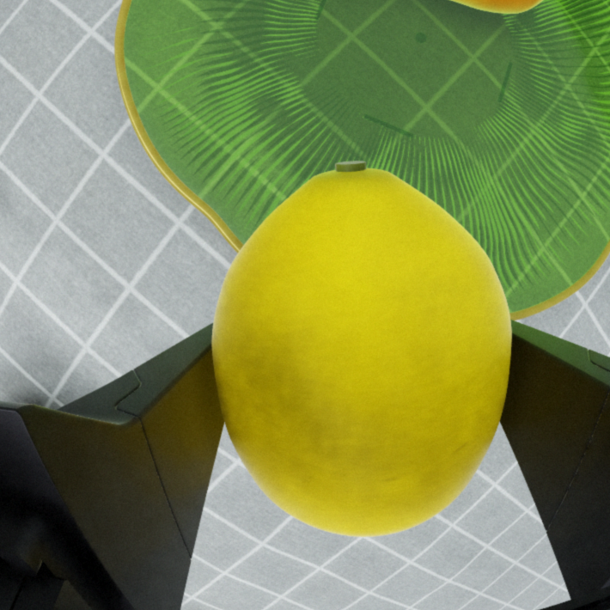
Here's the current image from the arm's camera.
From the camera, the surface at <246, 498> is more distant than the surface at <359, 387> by 6.0 inches.
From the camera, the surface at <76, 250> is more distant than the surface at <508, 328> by 4.0 inches.
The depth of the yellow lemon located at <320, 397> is 2.5 inches.
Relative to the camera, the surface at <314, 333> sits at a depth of 2.5 inches.
